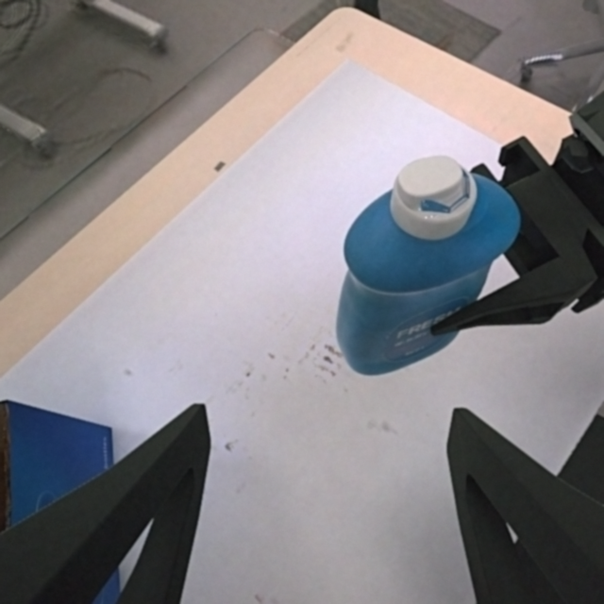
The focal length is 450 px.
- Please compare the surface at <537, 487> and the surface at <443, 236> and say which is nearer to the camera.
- The surface at <537, 487>.
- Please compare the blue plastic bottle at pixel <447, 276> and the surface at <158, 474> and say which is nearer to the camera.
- The surface at <158, 474>.
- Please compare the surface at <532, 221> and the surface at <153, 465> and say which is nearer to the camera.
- The surface at <153, 465>.
